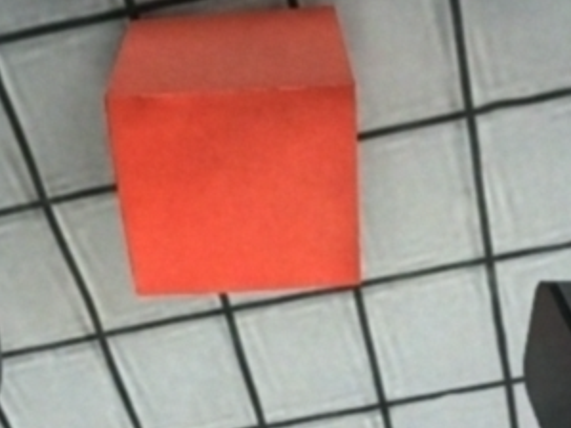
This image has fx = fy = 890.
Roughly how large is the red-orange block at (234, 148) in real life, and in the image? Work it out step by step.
True size ≈ 6.5 cm
Endpoints: (224, 13), (245, 292)
Apparent size = √((245 - 224)² + (292 - 13)²) = 280 px
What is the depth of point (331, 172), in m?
0.183
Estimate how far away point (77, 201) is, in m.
0.239
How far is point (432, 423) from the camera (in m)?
0.277
